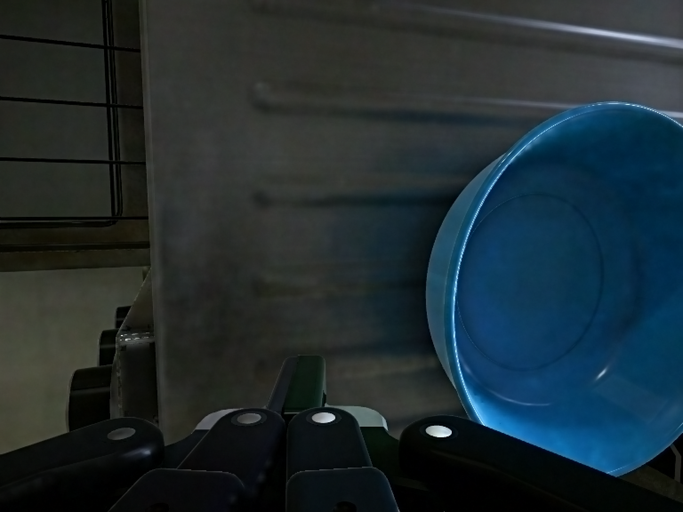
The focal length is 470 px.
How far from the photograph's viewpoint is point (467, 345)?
16.8cm

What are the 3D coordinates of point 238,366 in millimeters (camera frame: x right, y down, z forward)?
(-32, 35, 149)

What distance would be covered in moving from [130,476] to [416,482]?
0.135 ft

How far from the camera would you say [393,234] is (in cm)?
16.2

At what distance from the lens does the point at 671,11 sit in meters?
0.193

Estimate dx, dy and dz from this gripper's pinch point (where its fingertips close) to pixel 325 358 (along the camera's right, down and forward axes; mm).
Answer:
(4, -2, 33)

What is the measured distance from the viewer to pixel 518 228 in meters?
0.172

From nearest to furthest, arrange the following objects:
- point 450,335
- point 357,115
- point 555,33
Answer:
point 450,335
point 357,115
point 555,33

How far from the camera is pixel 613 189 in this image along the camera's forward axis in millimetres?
176

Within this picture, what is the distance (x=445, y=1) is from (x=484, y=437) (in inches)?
5.76

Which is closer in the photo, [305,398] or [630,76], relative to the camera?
[305,398]

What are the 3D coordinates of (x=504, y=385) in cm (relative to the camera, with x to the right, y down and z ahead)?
(6.0, 4.8, 17.4)

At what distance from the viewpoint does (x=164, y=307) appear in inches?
5.53

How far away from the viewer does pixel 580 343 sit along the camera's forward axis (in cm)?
18.5

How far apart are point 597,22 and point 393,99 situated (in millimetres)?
93

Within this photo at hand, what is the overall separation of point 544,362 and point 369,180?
0.098 meters

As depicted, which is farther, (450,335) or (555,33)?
(555,33)

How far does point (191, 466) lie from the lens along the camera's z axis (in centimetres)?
6.4

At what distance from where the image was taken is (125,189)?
0.985 feet

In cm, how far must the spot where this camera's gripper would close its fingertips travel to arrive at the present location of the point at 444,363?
4.5

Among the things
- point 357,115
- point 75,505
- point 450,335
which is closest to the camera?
point 75,505

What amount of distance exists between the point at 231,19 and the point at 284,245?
6.9cm

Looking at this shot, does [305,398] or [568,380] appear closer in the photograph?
[305,398]

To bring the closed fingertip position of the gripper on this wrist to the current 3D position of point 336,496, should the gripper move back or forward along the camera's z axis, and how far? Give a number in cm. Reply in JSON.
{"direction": "back", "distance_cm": 7.4}

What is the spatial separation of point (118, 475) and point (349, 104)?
0.122 metres

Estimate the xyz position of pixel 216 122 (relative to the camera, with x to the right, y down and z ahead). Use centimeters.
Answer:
(-3.7, -4.0, 14.1)

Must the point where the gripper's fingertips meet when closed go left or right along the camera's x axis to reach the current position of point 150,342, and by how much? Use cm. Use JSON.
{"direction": "left", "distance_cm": 4.8}
